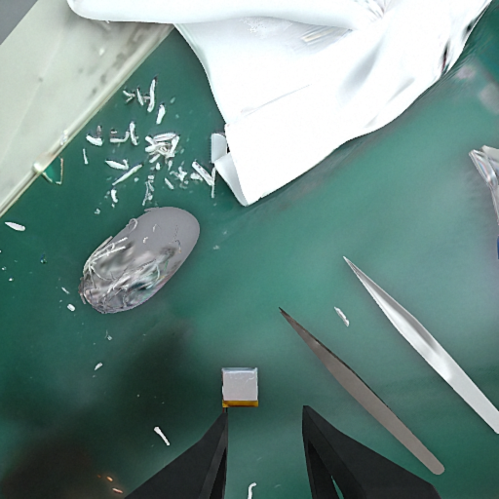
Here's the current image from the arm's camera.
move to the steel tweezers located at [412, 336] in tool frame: You'd move 7 centimetres to the right, 3 centimetres up and 2 centimetres forward.
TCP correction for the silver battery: 1 centimetre to the left; 1 centimetre up.
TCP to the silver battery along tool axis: 2 centimetres.
